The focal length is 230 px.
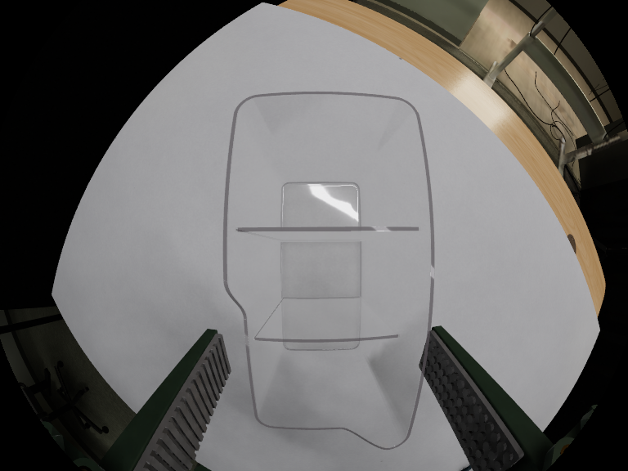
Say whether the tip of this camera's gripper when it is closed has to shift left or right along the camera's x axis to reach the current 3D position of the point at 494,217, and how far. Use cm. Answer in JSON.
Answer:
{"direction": "right", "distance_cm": 16.0}

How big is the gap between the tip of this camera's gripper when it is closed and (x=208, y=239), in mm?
116

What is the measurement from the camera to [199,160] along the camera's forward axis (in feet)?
0.546

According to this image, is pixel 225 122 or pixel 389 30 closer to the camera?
pixel 225 122

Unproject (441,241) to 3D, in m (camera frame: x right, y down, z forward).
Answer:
(0.101, 0.005, 0.162)

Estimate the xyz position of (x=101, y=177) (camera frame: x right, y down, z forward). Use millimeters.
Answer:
(-232, -63, 167)

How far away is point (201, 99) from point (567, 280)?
0.477 metres

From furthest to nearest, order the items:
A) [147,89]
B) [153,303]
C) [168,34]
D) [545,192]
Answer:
[147,89] → [168,34] → [545,192] → [153,303]

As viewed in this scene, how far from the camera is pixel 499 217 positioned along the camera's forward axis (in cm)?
16.3

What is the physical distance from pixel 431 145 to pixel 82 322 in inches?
16.50

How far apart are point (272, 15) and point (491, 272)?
364mm

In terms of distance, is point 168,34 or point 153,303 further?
point 168,34

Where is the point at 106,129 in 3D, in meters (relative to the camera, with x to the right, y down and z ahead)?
(-0.949, -0.485, 0.652)

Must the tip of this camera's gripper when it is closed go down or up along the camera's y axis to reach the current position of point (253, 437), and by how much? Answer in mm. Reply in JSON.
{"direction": "down", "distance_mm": 144}

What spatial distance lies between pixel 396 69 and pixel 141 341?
36.1 centimetres

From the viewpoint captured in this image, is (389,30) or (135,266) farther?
(389,30)

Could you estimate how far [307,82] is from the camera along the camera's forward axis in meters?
0.170

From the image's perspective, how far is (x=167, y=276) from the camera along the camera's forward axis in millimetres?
161

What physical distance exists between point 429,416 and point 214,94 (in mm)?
371

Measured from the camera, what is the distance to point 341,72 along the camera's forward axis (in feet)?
0.561

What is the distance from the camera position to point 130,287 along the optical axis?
160mm

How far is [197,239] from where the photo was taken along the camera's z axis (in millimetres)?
162

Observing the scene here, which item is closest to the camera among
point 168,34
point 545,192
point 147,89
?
point 545,192

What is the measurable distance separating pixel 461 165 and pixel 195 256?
0.237 m

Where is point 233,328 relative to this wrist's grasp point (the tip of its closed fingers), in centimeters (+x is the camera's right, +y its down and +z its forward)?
(-6.7, 2.3, 5.9)

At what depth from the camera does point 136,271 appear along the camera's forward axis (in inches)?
6.33

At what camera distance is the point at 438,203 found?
0.537ft
